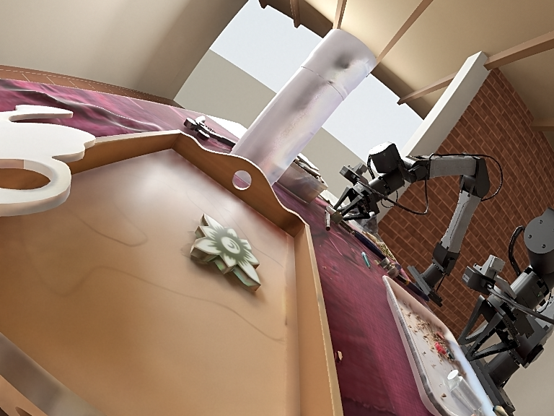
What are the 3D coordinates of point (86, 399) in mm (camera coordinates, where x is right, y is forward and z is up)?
(-60, 55, -61)

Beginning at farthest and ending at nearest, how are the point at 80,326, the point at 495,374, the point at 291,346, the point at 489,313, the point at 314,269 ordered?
the point at 495,374
the point at 489,313
the point at 314,269
the point at 291,346
the point at 80,326

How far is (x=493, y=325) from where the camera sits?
257 millimetres

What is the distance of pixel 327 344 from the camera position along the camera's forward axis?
136 millimetres

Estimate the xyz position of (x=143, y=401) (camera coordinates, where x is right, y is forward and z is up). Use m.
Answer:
(-0.046, 0.069, -0.067)

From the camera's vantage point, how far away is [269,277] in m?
0.205

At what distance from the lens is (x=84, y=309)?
8.2cm

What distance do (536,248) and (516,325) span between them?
0.105 metres

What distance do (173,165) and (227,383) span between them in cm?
21.4

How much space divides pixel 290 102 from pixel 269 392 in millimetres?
349

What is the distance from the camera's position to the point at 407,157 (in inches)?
26.79

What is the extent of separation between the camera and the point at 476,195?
67.5cm

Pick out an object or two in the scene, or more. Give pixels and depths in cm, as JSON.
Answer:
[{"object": "white cylinder", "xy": [322, 93], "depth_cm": 35.8}, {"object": "wheeled tile nippers", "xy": [200, 127], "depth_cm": 44.8}, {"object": "plastic syringe", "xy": [469, 397], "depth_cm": 20.7}]

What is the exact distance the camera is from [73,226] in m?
0.109

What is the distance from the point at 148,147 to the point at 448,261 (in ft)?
2.864

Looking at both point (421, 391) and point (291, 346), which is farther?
point (421, 391)

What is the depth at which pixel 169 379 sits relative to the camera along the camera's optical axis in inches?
3.32

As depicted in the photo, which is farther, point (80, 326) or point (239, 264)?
point (239, 264)
